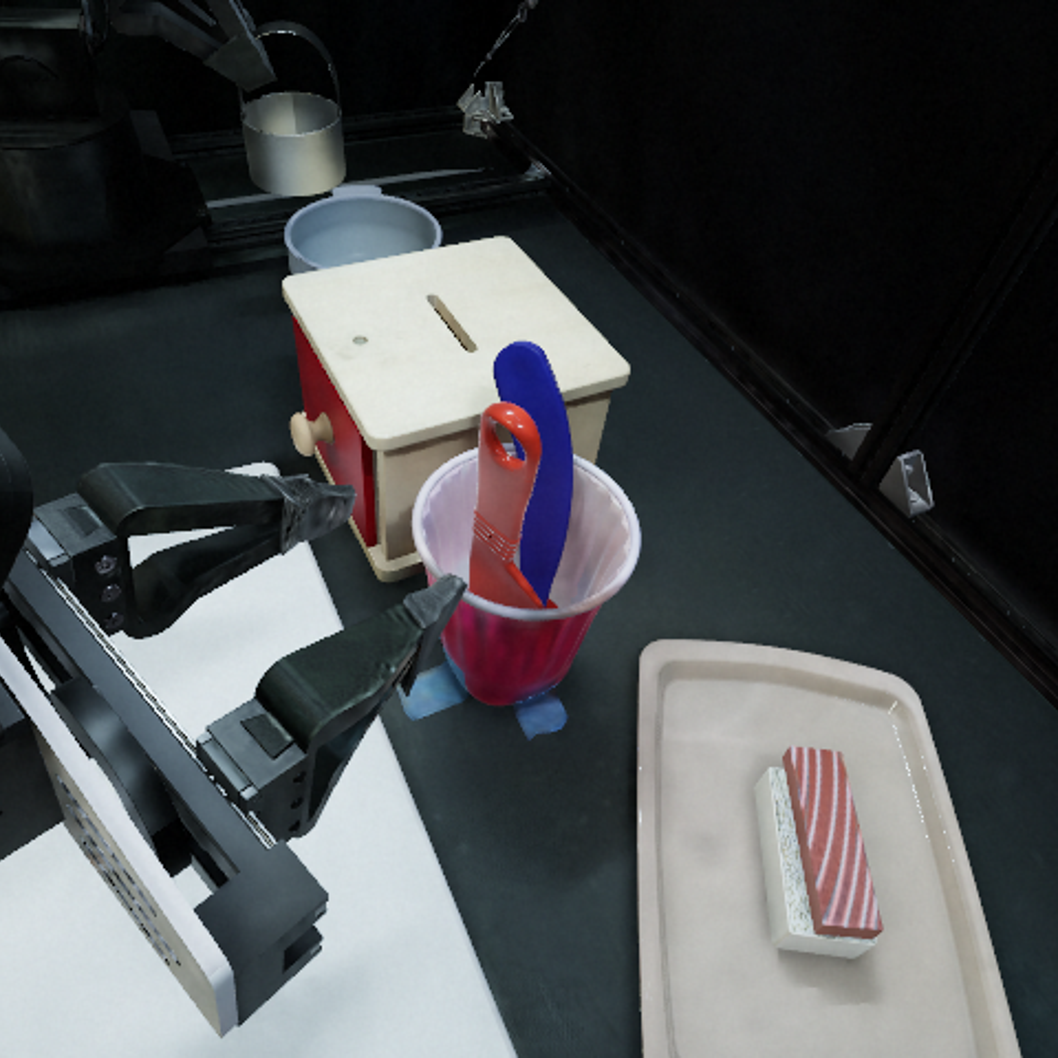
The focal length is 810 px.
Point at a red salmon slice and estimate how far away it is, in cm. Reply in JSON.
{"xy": [829, 851], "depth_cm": 34.1}
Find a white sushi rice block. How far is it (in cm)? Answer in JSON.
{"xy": [779, 876], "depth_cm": 34.6}
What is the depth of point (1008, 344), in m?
0.43
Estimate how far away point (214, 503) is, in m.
0.22
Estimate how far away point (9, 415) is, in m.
0.53
